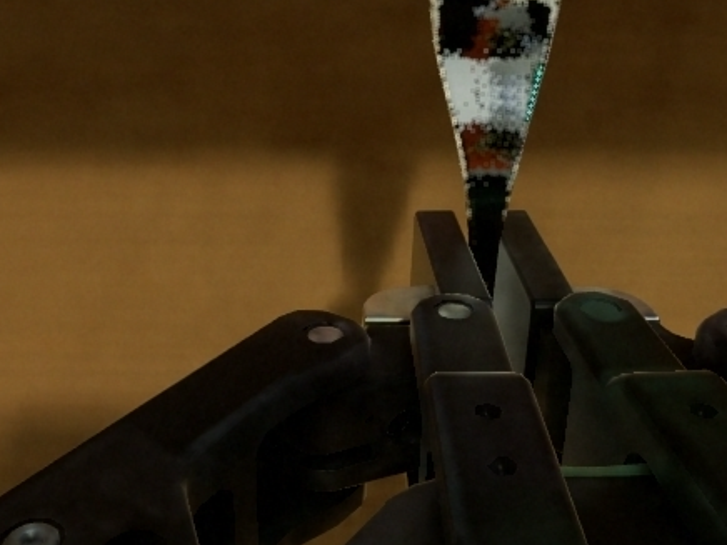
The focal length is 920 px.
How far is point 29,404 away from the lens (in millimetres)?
276

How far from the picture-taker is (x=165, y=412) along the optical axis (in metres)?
0.103

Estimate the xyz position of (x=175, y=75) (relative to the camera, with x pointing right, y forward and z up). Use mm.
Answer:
(-48, 234, 50)

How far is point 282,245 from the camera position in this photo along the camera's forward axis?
25.7 centimetres

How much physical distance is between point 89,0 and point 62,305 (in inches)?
3.45

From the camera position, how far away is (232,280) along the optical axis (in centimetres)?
26.1

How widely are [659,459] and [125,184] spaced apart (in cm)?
18.2

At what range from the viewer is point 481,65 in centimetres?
15.0

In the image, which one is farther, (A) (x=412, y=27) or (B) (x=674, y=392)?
(A) (x=412, y=27)

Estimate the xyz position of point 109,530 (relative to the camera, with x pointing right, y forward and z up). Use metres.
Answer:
(-0.024, 0.086, -0.024)

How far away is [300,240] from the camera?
0.843 ft

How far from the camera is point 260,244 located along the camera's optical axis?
25.7 centimetres

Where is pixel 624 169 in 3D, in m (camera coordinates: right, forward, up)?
(0.071, 0.253, 0.028)

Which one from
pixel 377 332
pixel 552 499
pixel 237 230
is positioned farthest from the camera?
pixel 237 230

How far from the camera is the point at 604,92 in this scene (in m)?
0.243

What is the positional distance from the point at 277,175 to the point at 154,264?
0.144ft

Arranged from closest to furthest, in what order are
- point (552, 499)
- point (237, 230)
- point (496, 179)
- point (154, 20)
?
point (552, 499) < point (496, 179) < point (154, 20) < point (237, 230)

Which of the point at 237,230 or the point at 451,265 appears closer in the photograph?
the point at 451,265

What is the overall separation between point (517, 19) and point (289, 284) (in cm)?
13.1

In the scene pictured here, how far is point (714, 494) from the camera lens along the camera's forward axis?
3.43 inches

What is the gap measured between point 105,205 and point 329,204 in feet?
0.200

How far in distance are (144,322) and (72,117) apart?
0.063 meters
